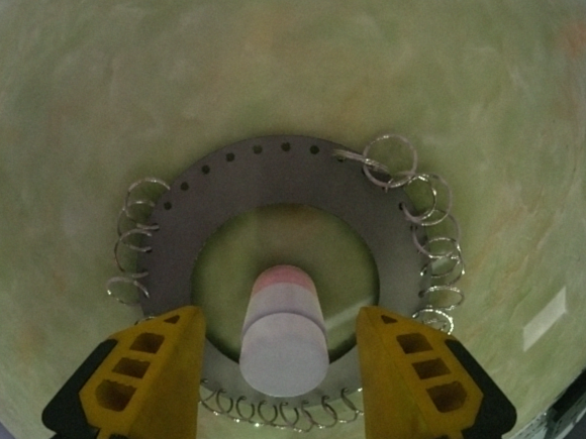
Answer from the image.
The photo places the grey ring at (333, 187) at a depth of eleven centimetres.
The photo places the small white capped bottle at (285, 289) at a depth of nine centimetres.
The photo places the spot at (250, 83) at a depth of ten centimetres.
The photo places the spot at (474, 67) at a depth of ten centimetres.
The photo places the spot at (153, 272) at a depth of eleven centimetres.
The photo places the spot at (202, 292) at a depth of twelve centimetres.
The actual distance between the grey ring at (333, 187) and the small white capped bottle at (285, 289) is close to four centimetres.
